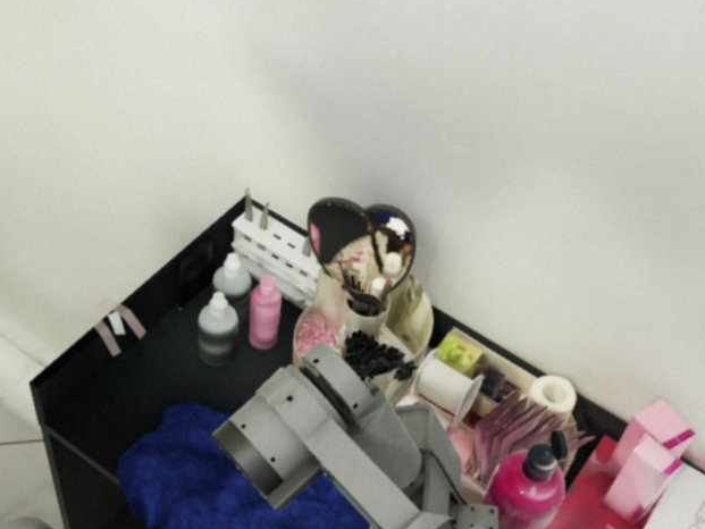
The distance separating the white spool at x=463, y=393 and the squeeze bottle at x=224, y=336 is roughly 273 millimeters.
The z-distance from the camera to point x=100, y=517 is 1379 millimeters.
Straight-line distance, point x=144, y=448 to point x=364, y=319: 270 millimeters.
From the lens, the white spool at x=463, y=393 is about 1092 millimeters away.
